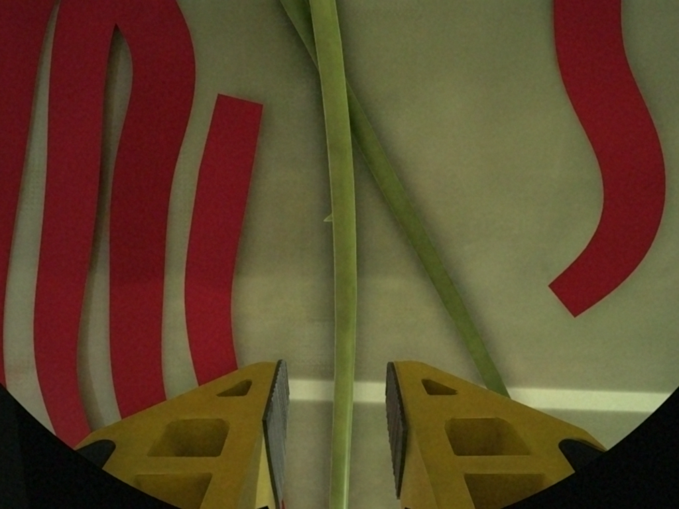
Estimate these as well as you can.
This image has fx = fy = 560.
Going 0.9 inches along the direction the fingers point: short of the rose at <342, 398> still? -> no
What distance lies between the red ribbon at <77, 53> and the tips of the gripper? (in inches) Spell it out. -> three inches
What is the current distance between the fingertips and the surface at <634, 397>? (in inches) Spell it out. -> three inches
Which side would I find the surface at <640, 29> on relative to my fingers, left or right? -> right
Please find the distance between the surface at <185, 39> and the gripper's fingertips. (in inches) Spell it out. -> three inches
